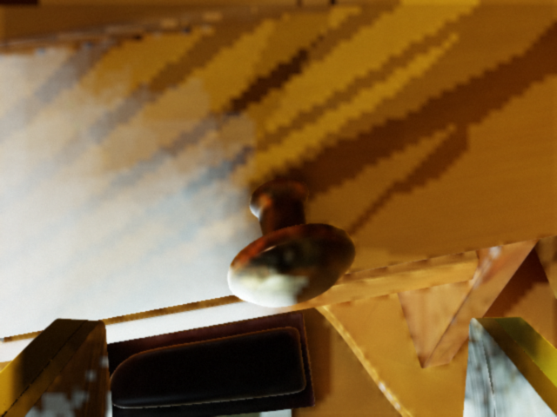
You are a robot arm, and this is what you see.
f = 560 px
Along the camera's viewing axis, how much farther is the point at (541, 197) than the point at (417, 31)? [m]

0.047 m

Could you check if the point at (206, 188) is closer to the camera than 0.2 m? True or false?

True

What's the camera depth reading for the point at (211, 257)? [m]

0.119 m

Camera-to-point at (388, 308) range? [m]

0.375 m

